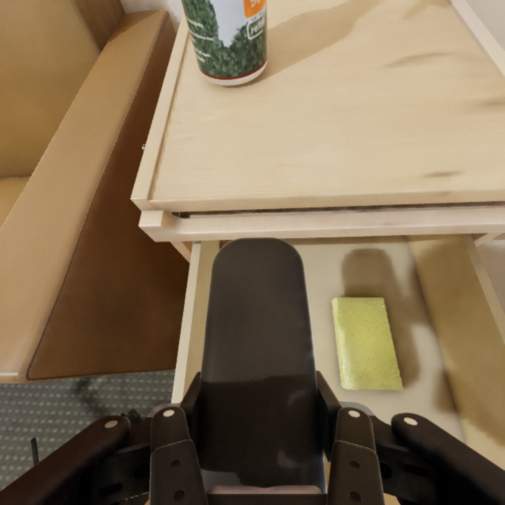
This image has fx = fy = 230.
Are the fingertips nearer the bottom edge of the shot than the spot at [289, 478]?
no
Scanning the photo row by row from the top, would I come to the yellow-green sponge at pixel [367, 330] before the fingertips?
yes
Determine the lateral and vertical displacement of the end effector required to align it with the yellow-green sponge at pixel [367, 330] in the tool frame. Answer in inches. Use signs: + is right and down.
(5.9, 0.4)
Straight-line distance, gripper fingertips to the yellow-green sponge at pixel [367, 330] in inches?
8.8
